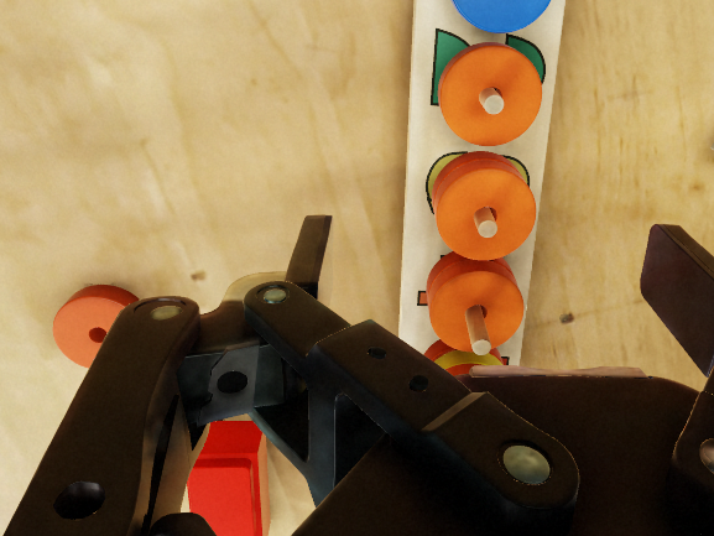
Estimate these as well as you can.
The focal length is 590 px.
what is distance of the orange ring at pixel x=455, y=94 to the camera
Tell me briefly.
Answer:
Depth: 7.8 in.
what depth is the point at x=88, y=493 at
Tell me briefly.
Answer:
Depth: 3.2 in.
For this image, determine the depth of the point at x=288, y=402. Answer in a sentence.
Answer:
The camera is 4.8 in from the point at x=288, y=402.
